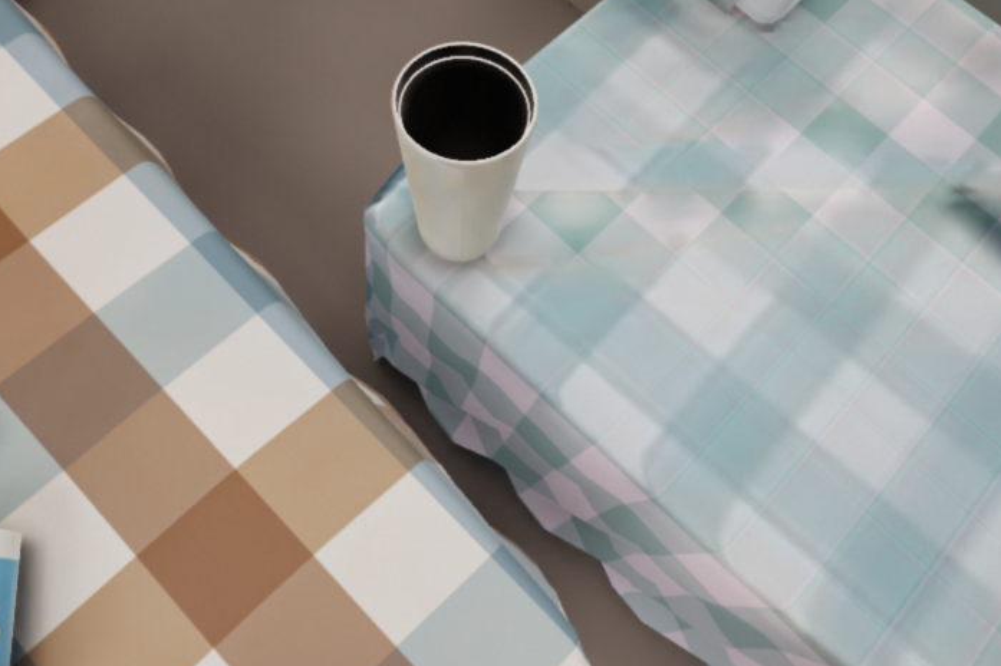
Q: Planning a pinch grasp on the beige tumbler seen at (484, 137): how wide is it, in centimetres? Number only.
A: 7.6
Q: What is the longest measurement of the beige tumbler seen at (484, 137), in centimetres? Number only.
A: 12.4
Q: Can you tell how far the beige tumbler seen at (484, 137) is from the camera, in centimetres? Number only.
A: 36.2
